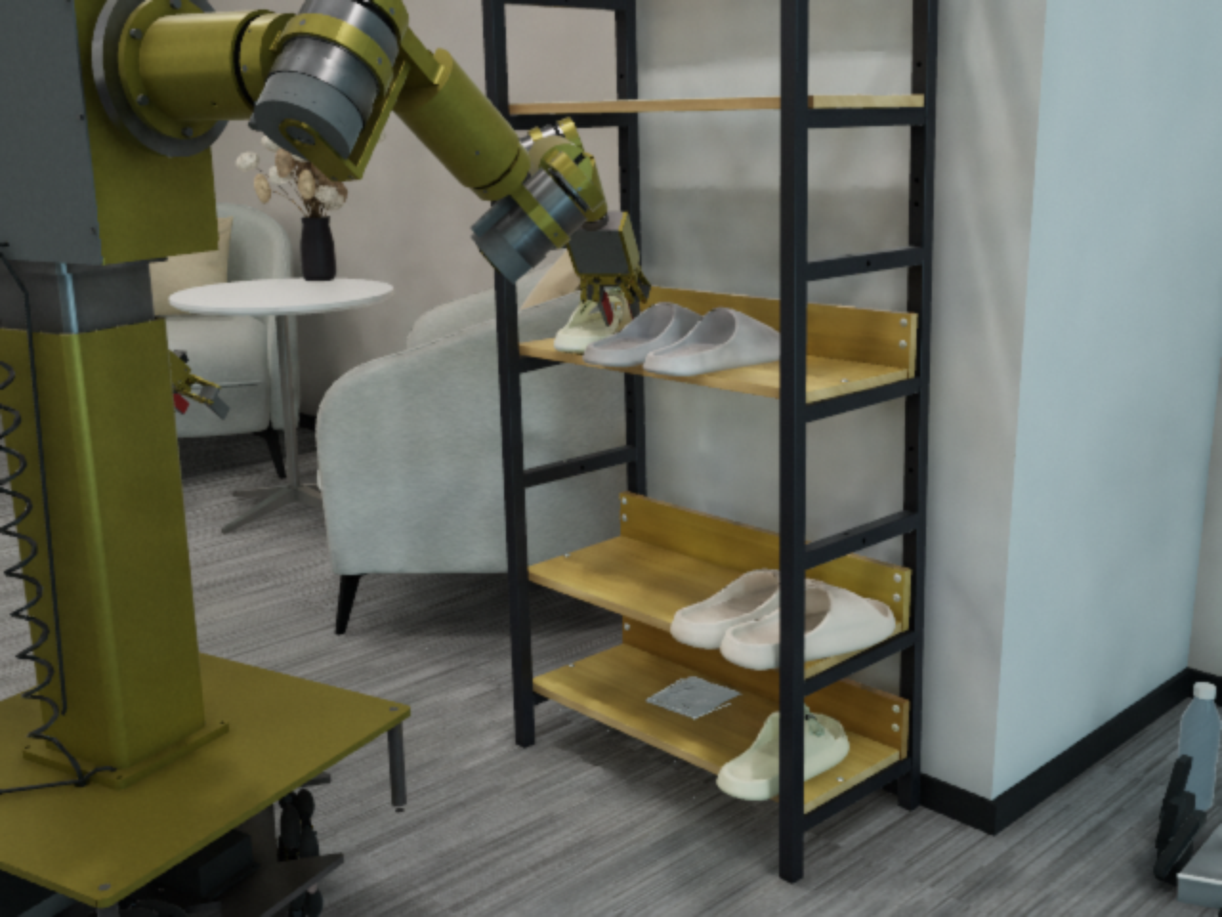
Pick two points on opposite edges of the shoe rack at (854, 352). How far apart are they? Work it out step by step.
Actual span ≈ 66.1 cm
Opposite edges: (502, 442), (927, 442)
Span in pixels = 927 - 502 = 425 px
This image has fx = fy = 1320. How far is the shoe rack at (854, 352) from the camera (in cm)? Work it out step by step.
Depth = focal length × actual span / span in pixels = 1320 × 66.1 / 425 = 205.3 cm
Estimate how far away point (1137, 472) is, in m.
2.10
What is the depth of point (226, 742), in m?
1.63
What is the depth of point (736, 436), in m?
2.18
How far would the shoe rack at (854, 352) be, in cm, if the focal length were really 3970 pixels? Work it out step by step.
Depth = focal length × actual span / span in pixels = 3970 × 66.1 / 425 = 617.5 cm
